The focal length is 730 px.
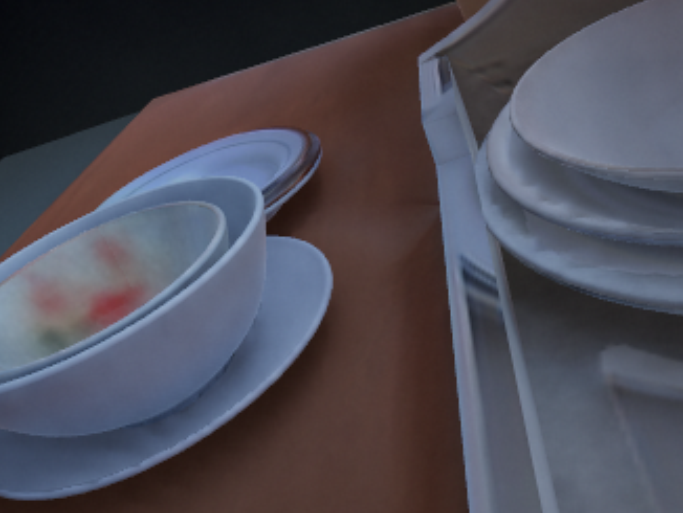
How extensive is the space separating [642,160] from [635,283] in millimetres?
81

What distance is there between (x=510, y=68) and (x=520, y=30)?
2.0cm

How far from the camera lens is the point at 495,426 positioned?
0.172 meters

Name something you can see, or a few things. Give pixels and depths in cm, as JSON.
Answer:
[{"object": "large white plate", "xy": [640, 109], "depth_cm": 28.9}]

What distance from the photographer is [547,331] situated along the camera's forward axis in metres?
0.243

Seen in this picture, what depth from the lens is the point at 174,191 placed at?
374 millimetres

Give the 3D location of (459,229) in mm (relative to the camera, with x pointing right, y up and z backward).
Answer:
(43, 10, -257)

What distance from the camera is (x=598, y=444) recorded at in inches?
7.64

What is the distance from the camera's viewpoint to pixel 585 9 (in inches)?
14.07

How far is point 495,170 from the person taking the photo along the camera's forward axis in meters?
0.262

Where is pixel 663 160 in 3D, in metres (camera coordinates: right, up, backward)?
(0.121, 0.036, -0.254)

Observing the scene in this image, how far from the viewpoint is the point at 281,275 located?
1.203 feet

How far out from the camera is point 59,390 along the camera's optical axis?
262 mm
